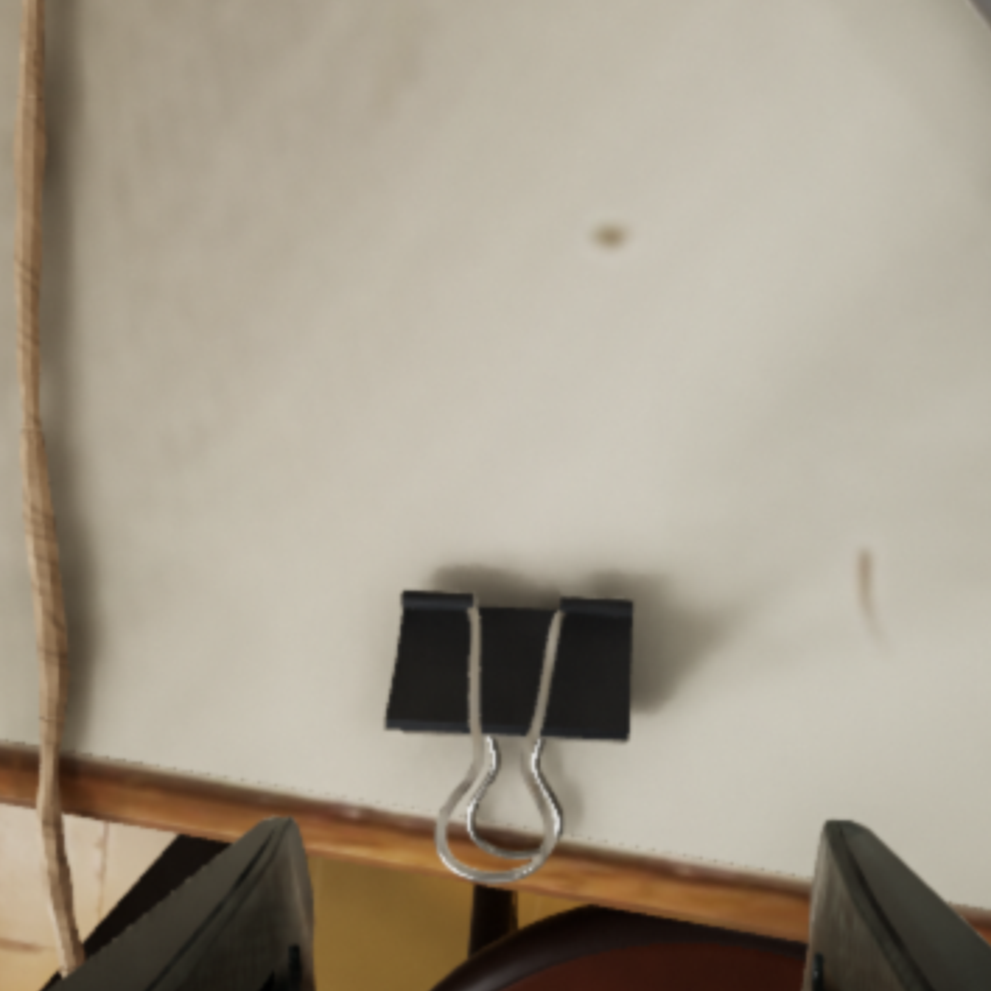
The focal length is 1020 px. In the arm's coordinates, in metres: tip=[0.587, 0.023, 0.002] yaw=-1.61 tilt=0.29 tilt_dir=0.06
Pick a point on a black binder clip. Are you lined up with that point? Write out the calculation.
Black binder clip: at (572, 681)
Spot straight below the gripper: (569, 736)
Offset right in the image ≈ 0.001 m
Offset up in the image ≈ 0.007 m
Image right, in the arm's axes = (cos(yaw), sin(yaw)) = (cos(-1.61), sin(-1.61)) = (-0.039, -0.999)
Image up, in the arm's axes = (-sin(yaw), cos(yaw)) = (0.999, -0.039)
Move = offset right · image right + offset up · image up = 0.001 · (-0.039, -0.999) + 0.007 · (0.999, -0.039) = (0.007, -0.001) m
New position = tip + move = (0.587, 0.023) + (0.007, -0.001) = (0.594, 0.022) m
Distance to move = √(0.007² + (-0.001)²) = 0.007 m
Lined up (within 0.02 m)? 0.007 < 0.02, so yes
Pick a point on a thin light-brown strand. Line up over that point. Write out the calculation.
Thin light-brown strand: at (26, 166)
Spot straight below the gripper: (569, 736)
Offset right in the image ≈ -0.069 m
Offset up in the image ≈ 0.072 m
Image right, in the arm's axes = (cos(yaw), sin(yaw)) = (cos(-1.61), sin(-1.61)) = (-0.039, -0.999)
Image up, in the arm's axes = (-sin(yaw), cos(yaw)) = (0.999, -0.039)
Move = offset right · image right + offset up · image up = -0.069 · (-0.039, -0.999) + 0.072 · (0.999, -0.039) = (0.075, 0.066) m
New position = tip + move = (0.587, 0.023) + (0.075, 0.066) = (0.662, 0.089) m
Distance to move = √(0.075² + 0.066²) = 0.100 m
Lined up before moving (within 0.02 m)? 0.100 ≥ 0.02, so no
